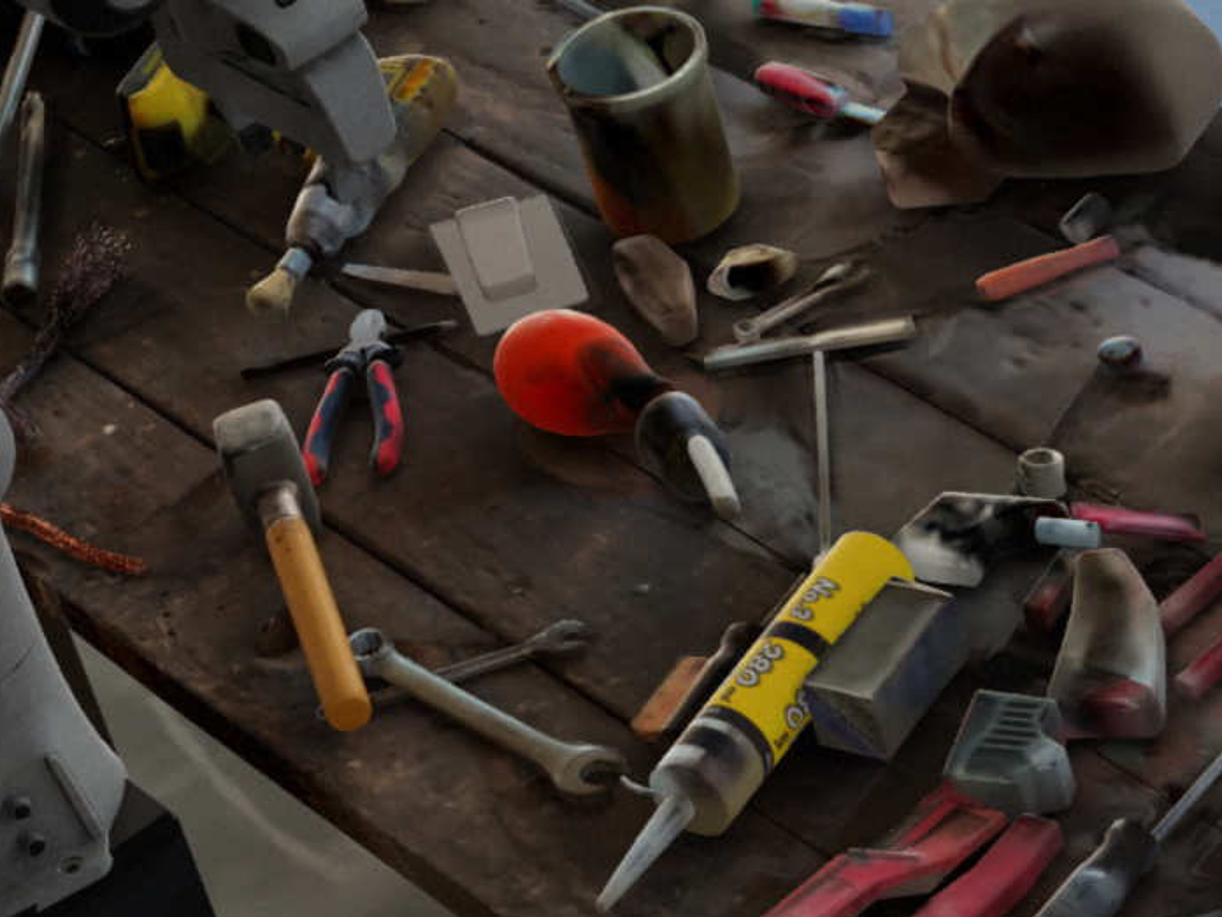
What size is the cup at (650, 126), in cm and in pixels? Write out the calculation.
Physical size ≈ 16.4 cm
Edge pixels: (612, 12), (688, 240)
Size in pixels = √((688 - 612)² + (240 - 12)²) = 240 px
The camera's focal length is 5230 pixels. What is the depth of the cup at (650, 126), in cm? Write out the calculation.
Distance from the camera = focal length × physical size / size in pixels = 5230 × 16.4 / 240 = 357.4 cm
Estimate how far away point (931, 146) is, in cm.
352.0
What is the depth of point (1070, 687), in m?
3.110
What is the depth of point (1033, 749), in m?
3.064
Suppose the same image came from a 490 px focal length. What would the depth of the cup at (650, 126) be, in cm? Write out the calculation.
Distance from the camera = focal length × physical size / size in pixels = 490 × 16.4 / 240 = 33.5 cm
